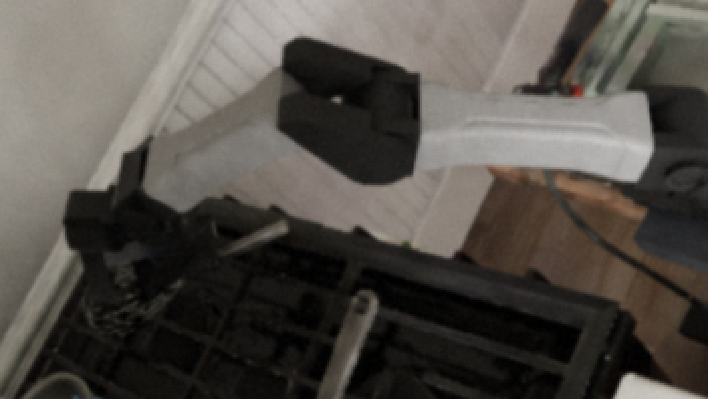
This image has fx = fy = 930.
Q: In the actual world, the pot at [342, 354] is how far from the spot at [556, 104]? Tell me briefly.
A: 30 centimeters
Q: Answer this for the image: the spot at [693, 358] closer to the camera than the pot at [342, 354]?
A: no
Q: Depth of the spot at [556, 104] from the viewer? Tell me briefly.
A: Estimated at 80 centimeters.
Q: Does the spot at [244, 288] lie farther from the camera than the spot at [26, 171]?
A: no
